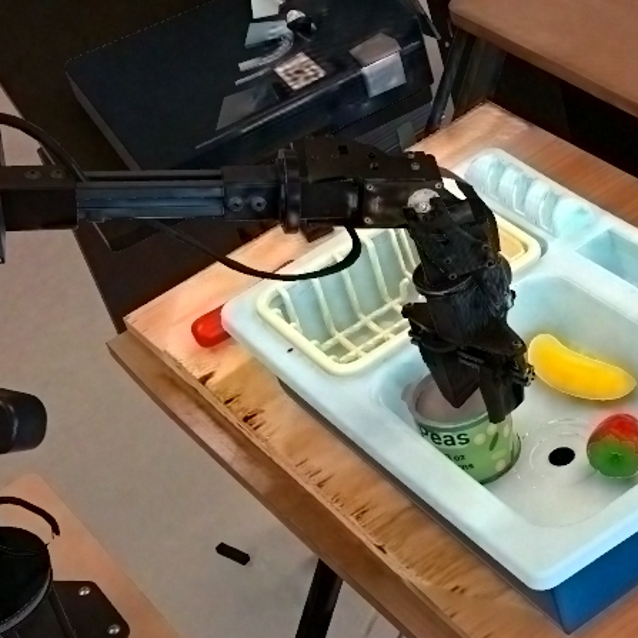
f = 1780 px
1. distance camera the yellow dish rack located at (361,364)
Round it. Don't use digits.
One hundred twenty centimetres.
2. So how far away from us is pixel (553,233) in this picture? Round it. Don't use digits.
One hundred twenty-six centimetres.
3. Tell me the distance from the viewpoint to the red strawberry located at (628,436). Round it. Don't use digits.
One hundred twelve centimetres.
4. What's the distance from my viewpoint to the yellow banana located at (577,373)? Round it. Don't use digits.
One hundred nineteen centimetres.
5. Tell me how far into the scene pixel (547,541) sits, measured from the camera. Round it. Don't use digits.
One hundred four centimetres.
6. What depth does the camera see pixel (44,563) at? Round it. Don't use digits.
One hundred sixteen centimetres.
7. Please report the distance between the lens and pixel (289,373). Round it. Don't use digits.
One hundred twenty-three centimetres.
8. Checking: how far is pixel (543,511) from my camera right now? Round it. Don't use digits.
One hundred fourteen centimetres.
